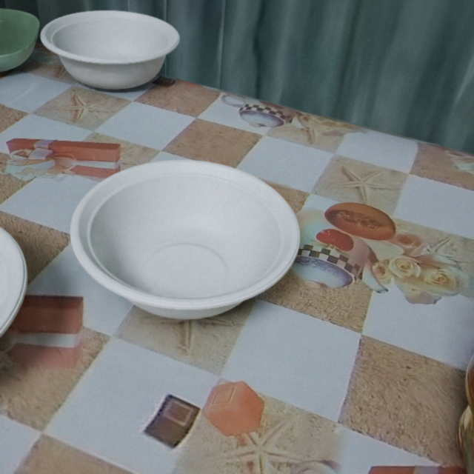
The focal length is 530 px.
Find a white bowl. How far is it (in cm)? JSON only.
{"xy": [87, 35], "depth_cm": 57.9}
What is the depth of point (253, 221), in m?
0.361
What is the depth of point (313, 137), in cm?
50.2
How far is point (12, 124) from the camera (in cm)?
47.4
